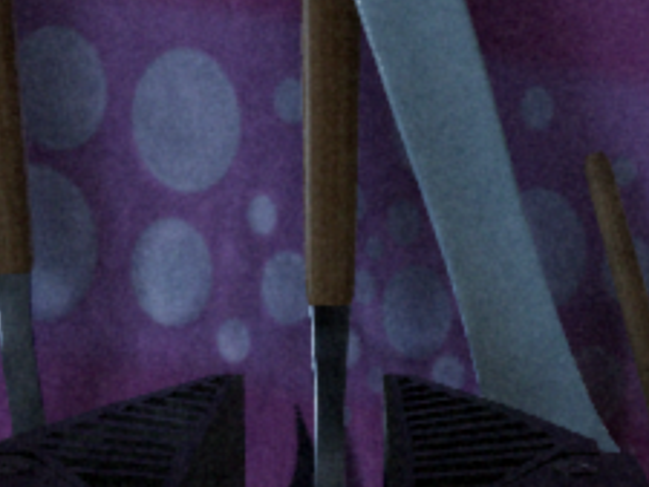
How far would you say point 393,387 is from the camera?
0.185 m

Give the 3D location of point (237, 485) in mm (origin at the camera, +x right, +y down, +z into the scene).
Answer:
(-12, 35, 188)

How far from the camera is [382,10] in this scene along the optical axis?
0.678 feet

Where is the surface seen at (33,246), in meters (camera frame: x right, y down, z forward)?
(-0.047, 0.001, 0.216)

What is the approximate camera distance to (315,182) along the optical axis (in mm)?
211

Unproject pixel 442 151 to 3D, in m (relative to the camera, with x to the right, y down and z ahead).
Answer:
(0.019, -0.015, 0.209)

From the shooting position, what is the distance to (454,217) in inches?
8.25

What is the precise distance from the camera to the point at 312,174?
0.692ft

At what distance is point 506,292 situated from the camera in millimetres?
212

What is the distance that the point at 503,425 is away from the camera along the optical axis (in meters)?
0.165

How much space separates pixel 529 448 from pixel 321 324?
65 millimetres

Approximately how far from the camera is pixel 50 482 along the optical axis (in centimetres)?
14.4

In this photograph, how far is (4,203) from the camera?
0.695ft
